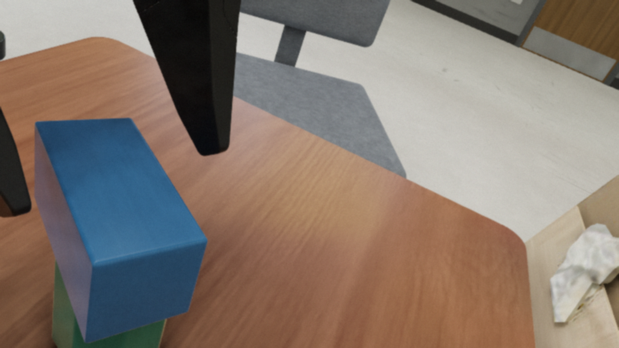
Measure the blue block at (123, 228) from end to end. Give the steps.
Actual size ≈ 6.4 cm
Edge pixels: (86, 119), (156, 322)
Size in the image = √((156 − 86)² + (322 − 119)²) = 215 px
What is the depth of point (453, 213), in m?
0.312
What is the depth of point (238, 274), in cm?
21.1
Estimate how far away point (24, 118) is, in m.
0.251
